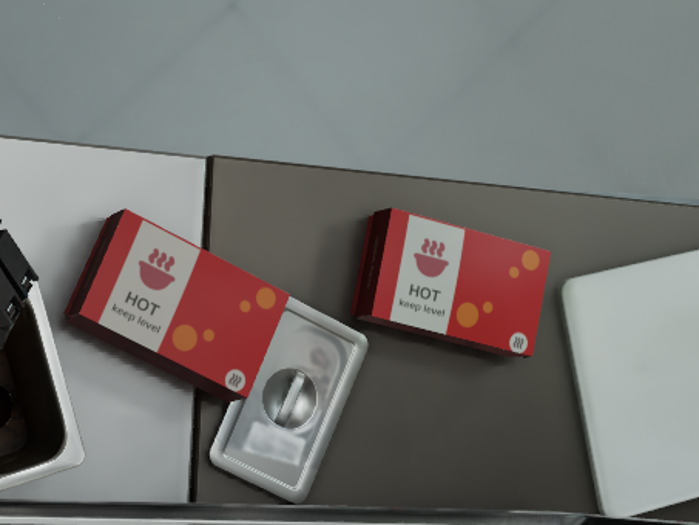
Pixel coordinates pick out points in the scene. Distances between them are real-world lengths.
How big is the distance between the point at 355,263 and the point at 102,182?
26.7 centimetres

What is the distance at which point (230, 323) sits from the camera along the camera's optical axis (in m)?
2.058

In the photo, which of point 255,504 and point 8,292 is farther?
point 255,504

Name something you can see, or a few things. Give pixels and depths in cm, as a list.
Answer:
- red food box [209,298]: 205.0 cm

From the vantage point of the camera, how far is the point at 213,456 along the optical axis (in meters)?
2.100

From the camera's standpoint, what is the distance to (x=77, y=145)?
207.0cm

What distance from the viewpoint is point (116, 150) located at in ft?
6.843

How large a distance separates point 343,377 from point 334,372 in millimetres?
11

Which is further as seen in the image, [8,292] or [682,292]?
[682,292]

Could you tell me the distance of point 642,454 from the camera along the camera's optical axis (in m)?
2.296

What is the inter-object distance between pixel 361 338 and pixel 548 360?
21.4 cm

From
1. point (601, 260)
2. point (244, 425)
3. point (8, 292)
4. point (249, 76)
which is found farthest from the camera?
point (249, 76)

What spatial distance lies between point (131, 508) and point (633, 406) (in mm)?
584

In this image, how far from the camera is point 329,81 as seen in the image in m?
3.053

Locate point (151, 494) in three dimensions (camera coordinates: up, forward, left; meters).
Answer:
(-0.214, 2.081, 0.182)

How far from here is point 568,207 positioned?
90.15 inches

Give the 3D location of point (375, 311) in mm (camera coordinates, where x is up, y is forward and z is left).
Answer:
(-46, 2126, -25)

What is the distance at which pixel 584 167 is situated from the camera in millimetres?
3218
